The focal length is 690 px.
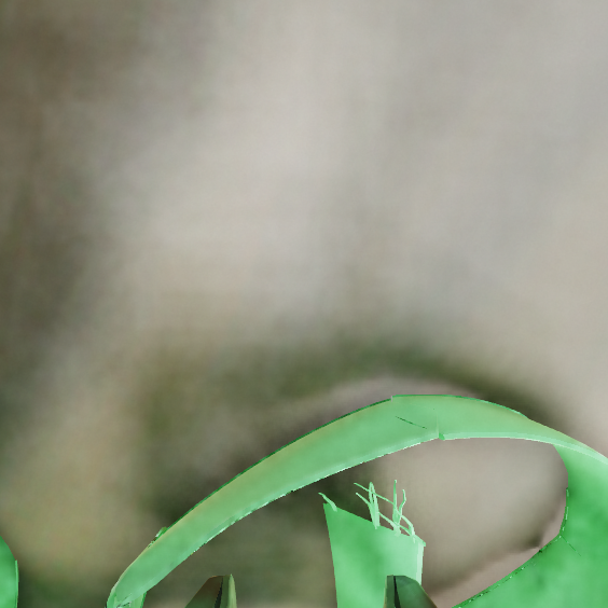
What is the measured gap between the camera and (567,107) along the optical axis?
0.085 meters

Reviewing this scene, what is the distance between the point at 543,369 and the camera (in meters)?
0.096

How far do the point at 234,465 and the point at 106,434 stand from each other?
0.020 metres

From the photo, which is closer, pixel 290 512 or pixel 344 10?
pixel 344 10

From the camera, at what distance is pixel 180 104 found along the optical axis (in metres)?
0.088

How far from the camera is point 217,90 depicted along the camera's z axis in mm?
87

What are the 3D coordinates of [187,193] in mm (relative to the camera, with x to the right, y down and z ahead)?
(-15, -15, 92)

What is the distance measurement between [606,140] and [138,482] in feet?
0.271

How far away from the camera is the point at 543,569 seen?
10.2cm

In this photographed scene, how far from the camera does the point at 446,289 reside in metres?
0.093

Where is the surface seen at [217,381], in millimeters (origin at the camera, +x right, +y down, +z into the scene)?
(-13, 11, 100)

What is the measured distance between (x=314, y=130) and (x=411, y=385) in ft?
0.124

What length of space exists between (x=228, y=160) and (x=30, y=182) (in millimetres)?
27

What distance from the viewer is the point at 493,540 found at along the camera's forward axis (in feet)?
0.348

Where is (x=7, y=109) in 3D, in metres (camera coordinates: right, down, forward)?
(-0.038, -0.025, 0.090)

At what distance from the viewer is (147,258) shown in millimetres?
95

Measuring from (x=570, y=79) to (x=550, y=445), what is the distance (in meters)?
0.051

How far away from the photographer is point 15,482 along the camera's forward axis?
10.9 cm

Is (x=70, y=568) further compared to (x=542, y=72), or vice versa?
(x=70, y=568)

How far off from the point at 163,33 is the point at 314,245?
0.105 ft

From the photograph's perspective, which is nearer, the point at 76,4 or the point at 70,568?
the point at 76,4
